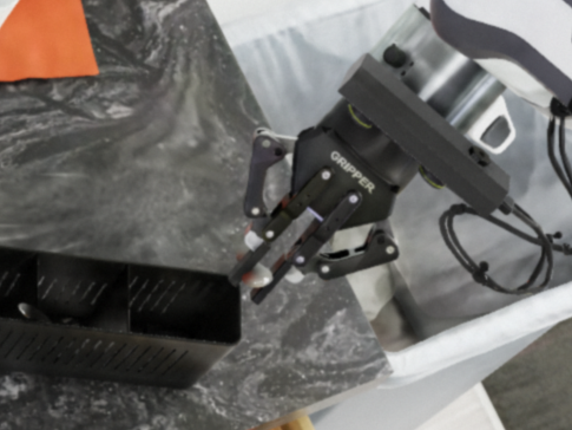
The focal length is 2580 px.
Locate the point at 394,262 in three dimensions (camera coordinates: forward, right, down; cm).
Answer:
(286.7, 12.1, 5.3)

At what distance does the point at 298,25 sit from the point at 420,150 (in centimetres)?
79.2

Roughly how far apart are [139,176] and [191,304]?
147 millimetres

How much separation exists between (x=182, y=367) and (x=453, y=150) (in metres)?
0.422

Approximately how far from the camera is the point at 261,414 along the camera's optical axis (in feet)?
6.866

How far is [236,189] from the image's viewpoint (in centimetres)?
217.1

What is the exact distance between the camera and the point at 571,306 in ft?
8.004

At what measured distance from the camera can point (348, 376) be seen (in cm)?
213.6

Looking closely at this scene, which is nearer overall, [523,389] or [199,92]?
[199,92]

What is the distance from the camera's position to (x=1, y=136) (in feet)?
6.928

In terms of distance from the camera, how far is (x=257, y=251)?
5.852ft

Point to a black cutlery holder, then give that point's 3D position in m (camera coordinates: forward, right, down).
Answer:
(211,310), at (2.053, -0.059, 0.076)

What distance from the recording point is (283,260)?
5.872ft

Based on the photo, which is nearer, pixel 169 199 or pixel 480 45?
pixel 480 45

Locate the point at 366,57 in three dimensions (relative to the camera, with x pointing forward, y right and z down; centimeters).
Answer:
(168.8, 5.3, -10.3)

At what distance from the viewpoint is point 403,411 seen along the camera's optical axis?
107.40 inches

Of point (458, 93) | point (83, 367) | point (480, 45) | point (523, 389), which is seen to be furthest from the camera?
point (523, 389)

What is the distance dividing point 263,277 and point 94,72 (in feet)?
1.482
